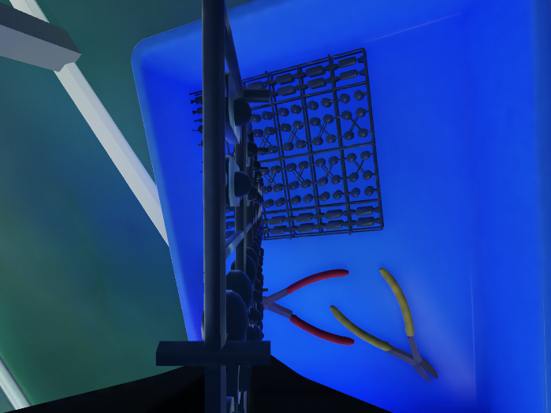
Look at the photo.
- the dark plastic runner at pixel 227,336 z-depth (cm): 3.7
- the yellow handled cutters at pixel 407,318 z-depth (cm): 30.8
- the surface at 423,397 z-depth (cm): 32.6
